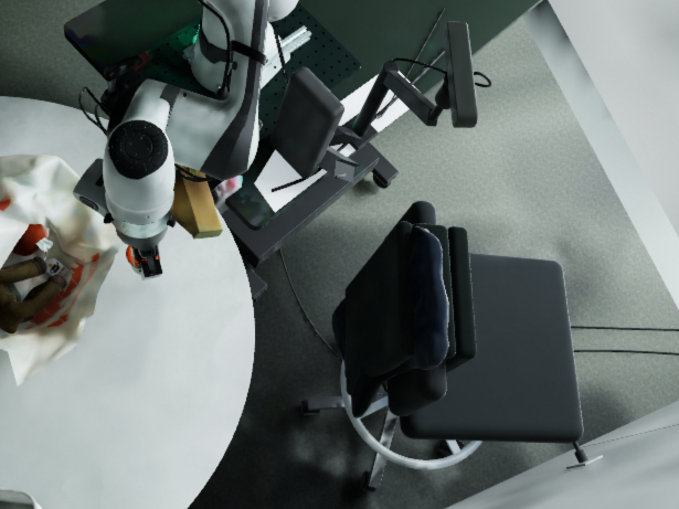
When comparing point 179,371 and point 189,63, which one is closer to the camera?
point 179,371

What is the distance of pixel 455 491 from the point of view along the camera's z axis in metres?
2.46

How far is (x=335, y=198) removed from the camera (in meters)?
2.54

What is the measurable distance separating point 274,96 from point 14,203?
608mm

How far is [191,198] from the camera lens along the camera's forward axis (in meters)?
1.05

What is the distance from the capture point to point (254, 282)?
2420 millimetres

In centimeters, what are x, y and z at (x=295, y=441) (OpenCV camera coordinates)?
(-14.2, 59.9, 239.0)

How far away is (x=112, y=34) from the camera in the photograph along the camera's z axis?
1.57 metres

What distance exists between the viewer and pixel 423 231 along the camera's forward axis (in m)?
1.36

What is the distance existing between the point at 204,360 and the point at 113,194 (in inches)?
19.11

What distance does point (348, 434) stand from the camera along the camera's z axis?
2441 millimetres

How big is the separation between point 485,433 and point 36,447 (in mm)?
926

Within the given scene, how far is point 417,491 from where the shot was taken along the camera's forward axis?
95.67 inches

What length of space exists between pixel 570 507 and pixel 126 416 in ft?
2.96

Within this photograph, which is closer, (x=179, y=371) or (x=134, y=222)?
(x=134, y=222)

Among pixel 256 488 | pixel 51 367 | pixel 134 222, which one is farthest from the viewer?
pixel 256 488

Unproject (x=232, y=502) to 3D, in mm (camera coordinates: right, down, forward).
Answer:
(-327, 759, 2275)

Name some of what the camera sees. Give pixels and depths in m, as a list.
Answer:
- papers (278, 169): 1.554 m
- brown moose toy (2, 314): 1.217 m
- seat (502, 373): 1.699 m
